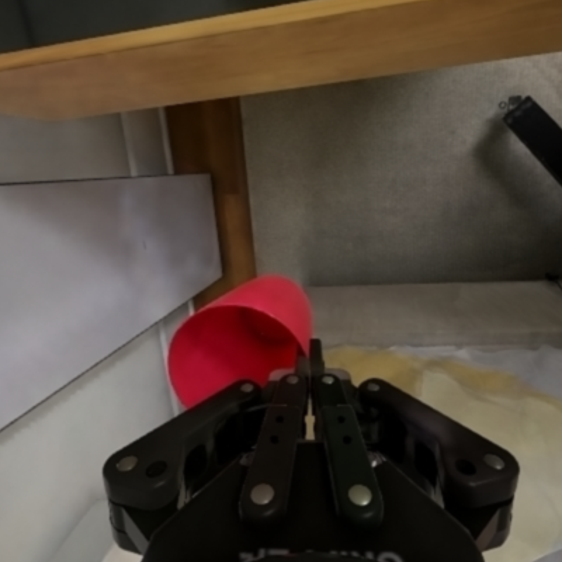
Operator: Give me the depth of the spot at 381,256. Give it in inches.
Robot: Estimated at 39.6 in.
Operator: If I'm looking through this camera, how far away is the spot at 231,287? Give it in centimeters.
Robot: Approximately 117.4 cm.
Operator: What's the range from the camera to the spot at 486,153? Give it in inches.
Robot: I'd say 33.1 in.
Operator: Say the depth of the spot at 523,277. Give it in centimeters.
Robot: It's 92.4 cm away.
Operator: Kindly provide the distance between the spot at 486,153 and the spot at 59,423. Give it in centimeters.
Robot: Around 117.4 cm, point to point.
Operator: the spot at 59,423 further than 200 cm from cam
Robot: No.
